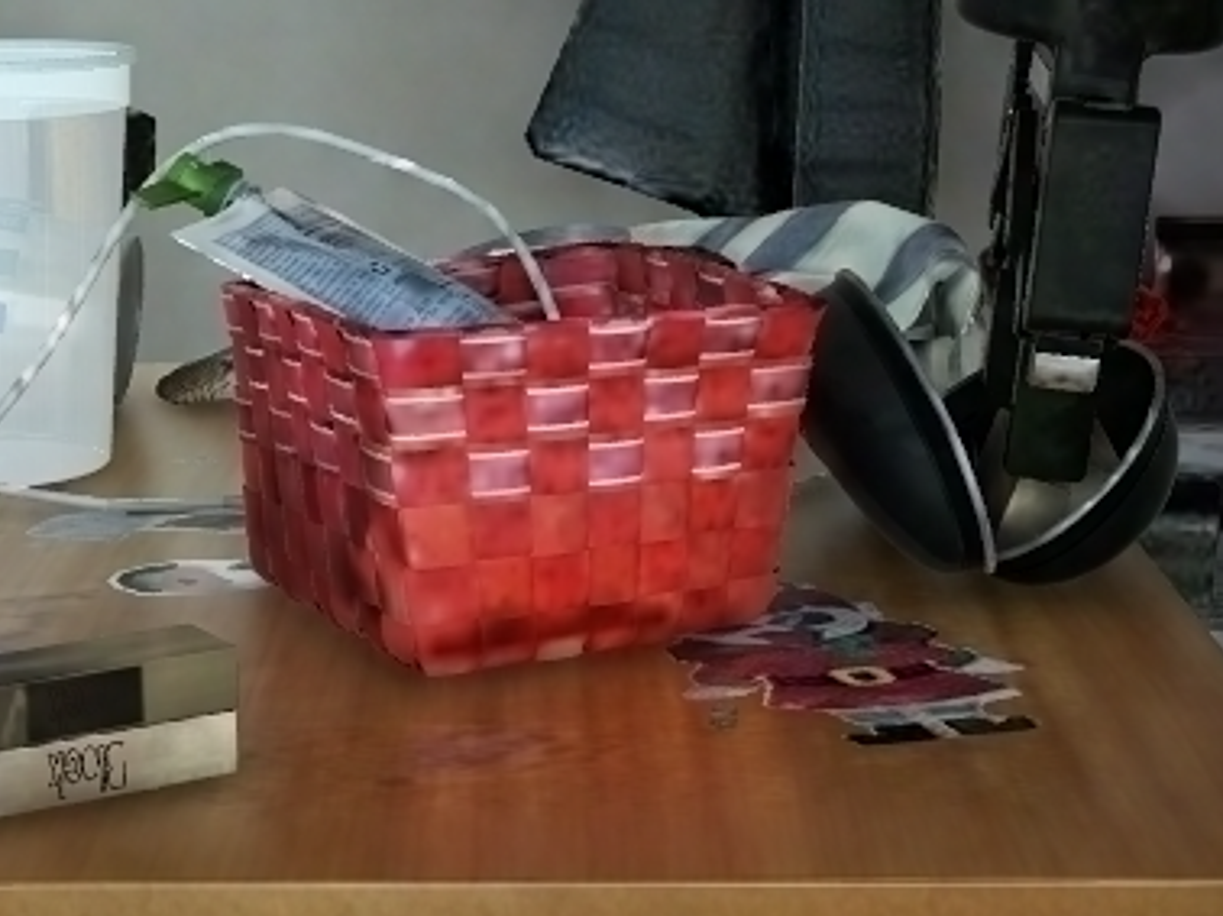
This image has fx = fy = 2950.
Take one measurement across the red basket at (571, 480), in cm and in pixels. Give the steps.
True size ≈ 15.6 cm
Edges: (243, 488), (798, 427)
Size in pixels = √((798 − 243)² + (488 − 427)²) = 558 px
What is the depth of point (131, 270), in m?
1.087
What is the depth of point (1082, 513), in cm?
79.3
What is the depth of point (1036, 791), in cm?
64.7
